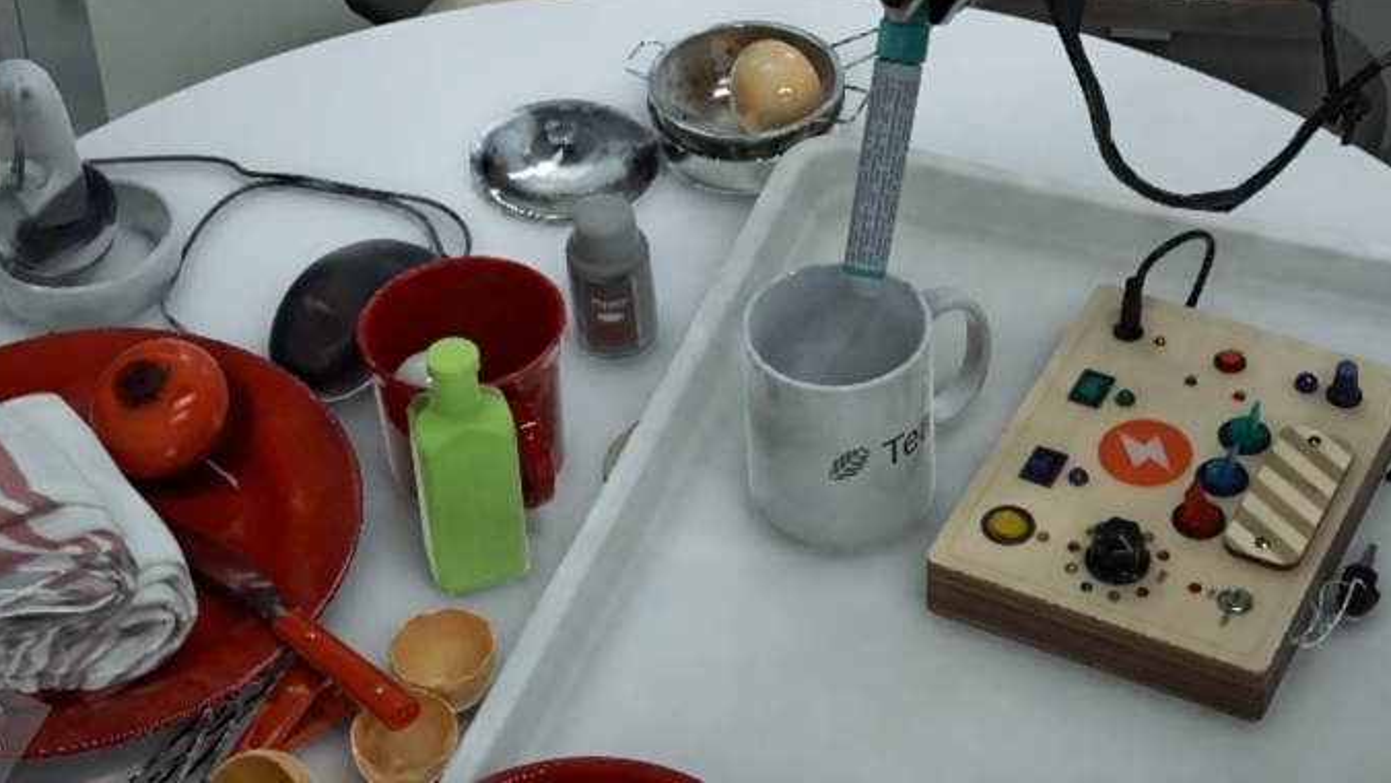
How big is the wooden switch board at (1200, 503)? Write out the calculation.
Actual size ≈ 16.6 cm
Opposite edges: (1001, 435), (1374, 563)
Size in pixels = √((1374 - 1001)² + (563 - 435)²) = 394 px
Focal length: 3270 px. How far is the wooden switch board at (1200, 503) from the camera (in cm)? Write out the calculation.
Distance = focal length × actual size / size in pixels = 3270 × 16.6 / 394 = 137.8 cm
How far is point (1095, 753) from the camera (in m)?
1.321
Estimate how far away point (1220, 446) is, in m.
1.415
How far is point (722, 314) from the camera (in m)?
1.507
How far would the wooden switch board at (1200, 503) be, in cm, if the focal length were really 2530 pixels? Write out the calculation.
Distance = focal length × actual size / size in pixels = 2530 × 16.6 / 394 = 106.6 cm
